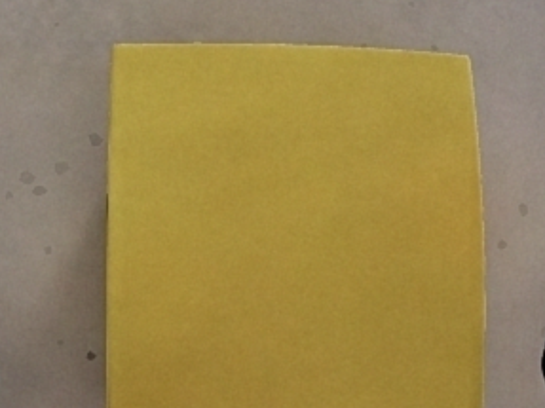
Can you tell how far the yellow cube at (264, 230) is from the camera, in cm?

9.2cm

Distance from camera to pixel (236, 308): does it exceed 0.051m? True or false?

true

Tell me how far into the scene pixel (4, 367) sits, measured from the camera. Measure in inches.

5.5in

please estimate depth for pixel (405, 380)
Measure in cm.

9.1cm

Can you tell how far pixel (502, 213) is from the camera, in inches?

6.4in

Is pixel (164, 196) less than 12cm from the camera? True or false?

true

